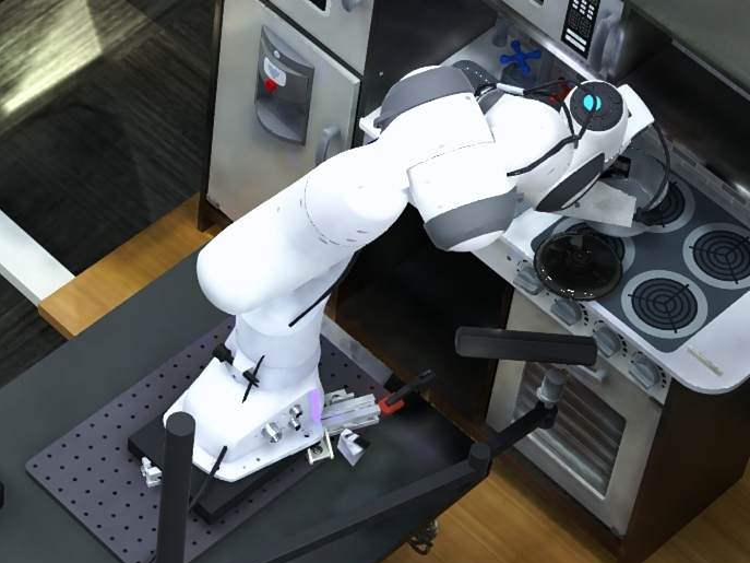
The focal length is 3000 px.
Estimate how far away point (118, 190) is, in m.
5.209
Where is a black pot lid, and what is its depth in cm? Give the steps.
Location: (590, 277)
Edge pixels: (534, 255), (622, 277)
Span in pixels = √((622 − 534)² + (277 − 255)²) = 91 px
Real span ≈ 12.4 cm
Distance = focal length × real span ÷ span in pixels = 3000 × 12.4 ÷ 91 = 408.8 cm
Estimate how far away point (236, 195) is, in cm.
467.1
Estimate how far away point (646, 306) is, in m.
4.097
